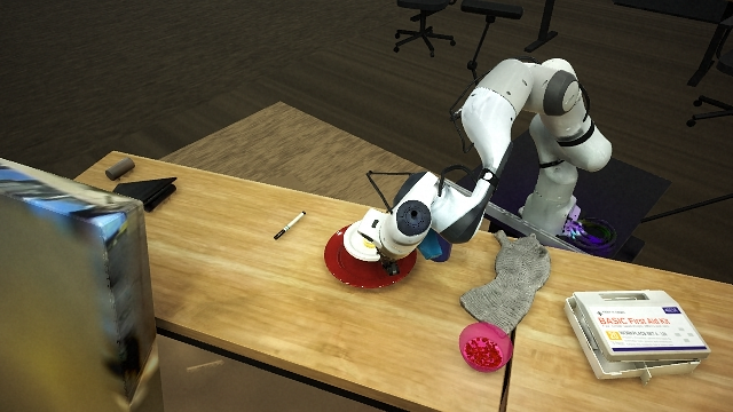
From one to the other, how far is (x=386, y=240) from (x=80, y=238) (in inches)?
24.14

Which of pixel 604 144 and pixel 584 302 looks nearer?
pixel 584 302

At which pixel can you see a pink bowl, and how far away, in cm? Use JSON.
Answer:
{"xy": [482, 332], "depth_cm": 112.8}

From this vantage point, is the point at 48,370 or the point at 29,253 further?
the point at 48,370

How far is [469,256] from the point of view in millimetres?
1343

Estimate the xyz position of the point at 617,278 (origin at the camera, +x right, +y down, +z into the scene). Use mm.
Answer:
(672, 194, 1270)

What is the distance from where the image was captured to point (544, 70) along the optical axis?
107.9 centimetres

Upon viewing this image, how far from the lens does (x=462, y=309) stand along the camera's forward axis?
1204mm

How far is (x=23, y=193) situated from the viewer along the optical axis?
96.9cm

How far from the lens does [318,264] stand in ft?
4.368

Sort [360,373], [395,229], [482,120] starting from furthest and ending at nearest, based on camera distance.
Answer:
[360,373]
[482,120]
[395,229]

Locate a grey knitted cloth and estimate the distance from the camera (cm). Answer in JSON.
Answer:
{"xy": [513, 290], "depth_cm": 122.1}

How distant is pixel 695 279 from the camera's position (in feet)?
4.138

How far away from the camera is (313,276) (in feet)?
4.263

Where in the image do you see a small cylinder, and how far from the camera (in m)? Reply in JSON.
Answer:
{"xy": [124, 169], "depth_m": 1.662}

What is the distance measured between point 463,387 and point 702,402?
50.1cm

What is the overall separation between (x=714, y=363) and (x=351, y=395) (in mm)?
831

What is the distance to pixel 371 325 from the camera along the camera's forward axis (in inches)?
46.15

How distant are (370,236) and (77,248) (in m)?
0.600

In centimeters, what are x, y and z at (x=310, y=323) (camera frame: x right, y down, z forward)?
(-13.8, 29.2, 118.1)
